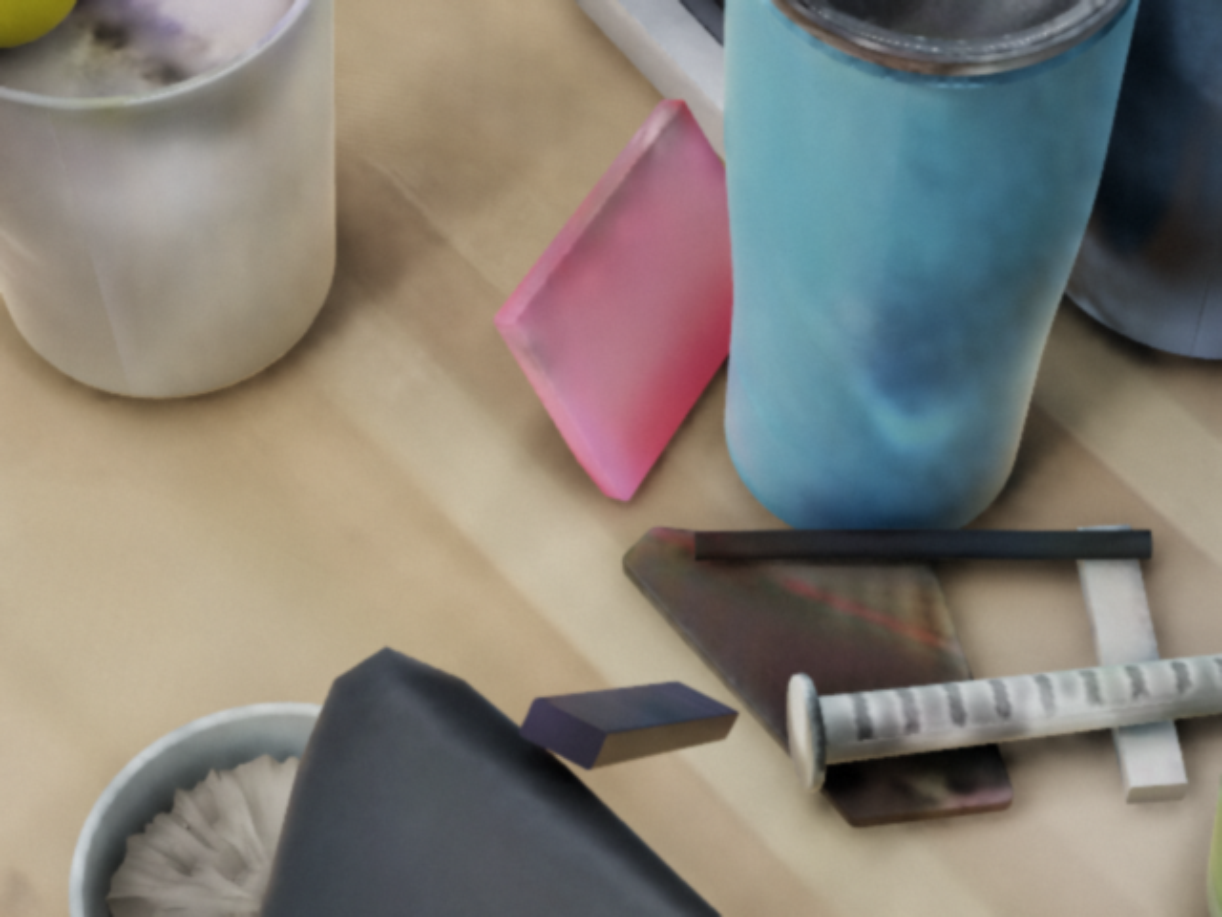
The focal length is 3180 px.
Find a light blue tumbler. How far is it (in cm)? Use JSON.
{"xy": [953, 274], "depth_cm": 65.7}
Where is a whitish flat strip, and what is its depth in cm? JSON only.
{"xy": [1133, 633], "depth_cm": 72.9}
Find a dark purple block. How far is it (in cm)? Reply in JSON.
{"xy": [587, 721], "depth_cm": 52.6}
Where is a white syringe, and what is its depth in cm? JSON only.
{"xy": [980, 702], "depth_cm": 69.8}
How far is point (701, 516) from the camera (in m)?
0.757
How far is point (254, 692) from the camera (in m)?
0.729
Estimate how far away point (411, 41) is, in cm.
84.6
